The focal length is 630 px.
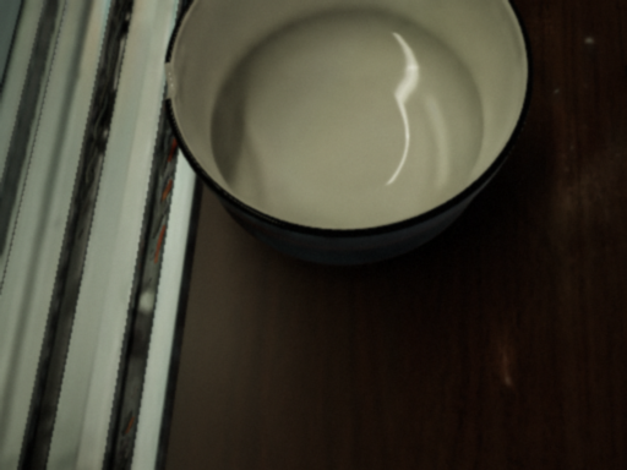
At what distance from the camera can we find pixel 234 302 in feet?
0.788

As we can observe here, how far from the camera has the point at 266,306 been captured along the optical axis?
0.785 feet

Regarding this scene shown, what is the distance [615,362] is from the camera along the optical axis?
8.94 inches

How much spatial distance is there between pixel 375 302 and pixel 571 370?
74 mm

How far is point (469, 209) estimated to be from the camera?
0.809 ft

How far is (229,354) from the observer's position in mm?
235

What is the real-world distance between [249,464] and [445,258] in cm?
10.4

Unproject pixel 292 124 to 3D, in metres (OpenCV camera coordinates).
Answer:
(-0.009, -0.044, 0.251)

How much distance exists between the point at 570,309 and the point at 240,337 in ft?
0.401

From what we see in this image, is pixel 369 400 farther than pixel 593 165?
No

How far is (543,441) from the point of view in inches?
8.68

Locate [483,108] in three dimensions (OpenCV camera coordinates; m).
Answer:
(0.062, -0.046, 0.231)

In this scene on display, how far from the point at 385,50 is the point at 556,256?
0.342 ft

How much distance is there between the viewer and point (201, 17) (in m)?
0.212

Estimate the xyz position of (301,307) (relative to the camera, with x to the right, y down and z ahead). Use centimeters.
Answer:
(-0.4, 2.7, 23.8)

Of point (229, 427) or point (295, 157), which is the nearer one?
point (229, 427)

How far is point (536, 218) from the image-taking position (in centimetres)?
24.4

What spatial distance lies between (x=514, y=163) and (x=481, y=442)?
107 mm

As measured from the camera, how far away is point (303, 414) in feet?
0.745

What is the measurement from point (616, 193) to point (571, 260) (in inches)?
1.31
